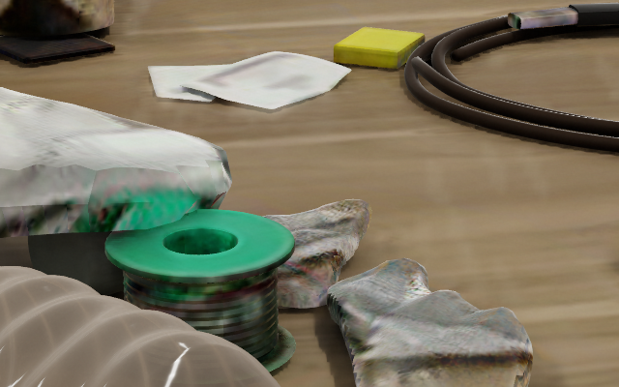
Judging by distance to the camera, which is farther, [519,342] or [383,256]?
[383,256]

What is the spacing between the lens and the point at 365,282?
0.503 m

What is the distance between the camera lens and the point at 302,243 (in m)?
0.543

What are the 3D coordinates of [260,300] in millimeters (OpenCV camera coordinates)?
(-12, 27, 478)

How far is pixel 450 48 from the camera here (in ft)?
2.535

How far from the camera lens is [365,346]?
1.552ft

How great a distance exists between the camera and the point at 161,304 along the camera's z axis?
47.2 cm

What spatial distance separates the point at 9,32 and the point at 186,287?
0.354 m

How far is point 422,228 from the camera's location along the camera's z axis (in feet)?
1.916

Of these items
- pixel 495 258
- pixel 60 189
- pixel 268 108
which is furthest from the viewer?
pixel 268 108

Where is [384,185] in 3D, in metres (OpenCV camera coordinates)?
(0.025, -0.003, 0.624)

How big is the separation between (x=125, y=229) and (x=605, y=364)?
0.424 feet

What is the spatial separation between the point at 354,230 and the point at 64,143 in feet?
0.331

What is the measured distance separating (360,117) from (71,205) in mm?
248

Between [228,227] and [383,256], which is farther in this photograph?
[383,256]

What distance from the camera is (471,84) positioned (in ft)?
2.431

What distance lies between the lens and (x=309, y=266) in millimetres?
532
